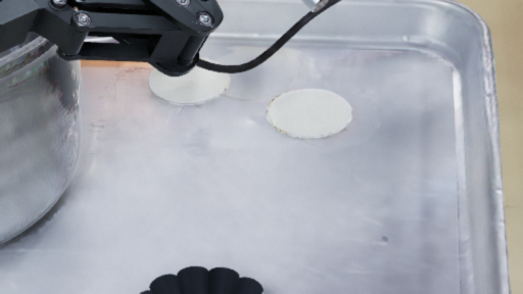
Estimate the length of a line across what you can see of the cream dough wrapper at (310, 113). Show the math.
Actual size ~ 4.7 cm
Opposite edges: (265, 113), (352, 113)
Size in pixels = 352 - 265 = 87 px
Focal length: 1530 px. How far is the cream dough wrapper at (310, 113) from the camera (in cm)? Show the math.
Distance from the camera = focal length * actual size / size in pixels = 1530 * 4.7 / 87 = 82.7 cm
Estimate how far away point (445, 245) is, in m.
0.742
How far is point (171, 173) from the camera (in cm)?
78.9
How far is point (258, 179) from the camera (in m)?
0.784
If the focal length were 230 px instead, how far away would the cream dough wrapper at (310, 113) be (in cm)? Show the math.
Distance from the camera = focal length * actual size / size in pixels = 230 * 4.7 / 87 = 12.4 cm
